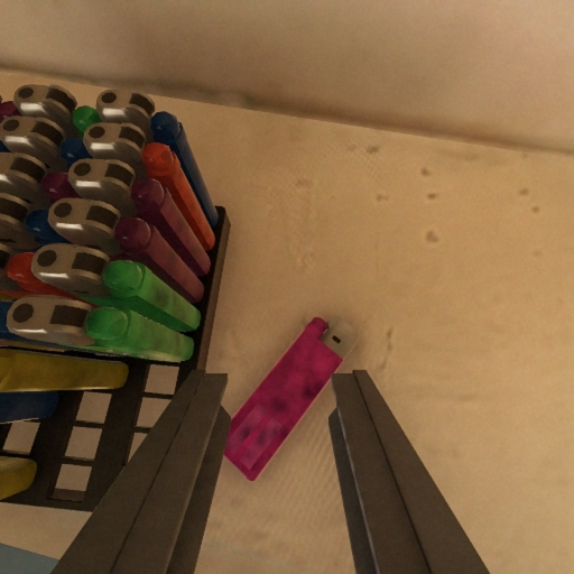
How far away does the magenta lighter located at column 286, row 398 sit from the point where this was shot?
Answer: About 4.7 in.
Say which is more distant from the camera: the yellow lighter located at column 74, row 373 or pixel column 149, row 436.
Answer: The yellow lighter located at column 74, row 373.
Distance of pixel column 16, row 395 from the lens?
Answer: About 3.9 in.
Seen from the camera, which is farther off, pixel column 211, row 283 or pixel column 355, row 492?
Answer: Pixel column 211, row 283.
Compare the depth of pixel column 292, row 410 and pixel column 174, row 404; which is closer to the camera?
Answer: Pixel column 174, row 404.
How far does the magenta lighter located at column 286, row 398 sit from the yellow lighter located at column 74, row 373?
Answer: About 3.1 in.
